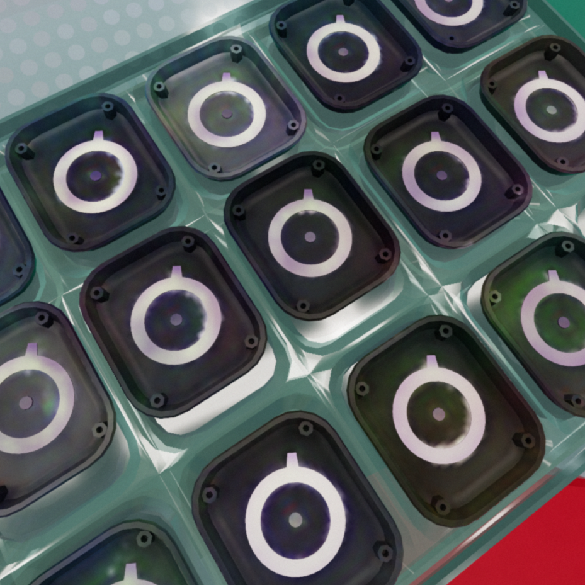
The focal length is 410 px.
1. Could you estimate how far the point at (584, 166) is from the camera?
0.119 metres or so.
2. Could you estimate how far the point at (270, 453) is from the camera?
0.098 metres or so.
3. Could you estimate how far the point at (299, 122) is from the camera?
0.120 metres or so.
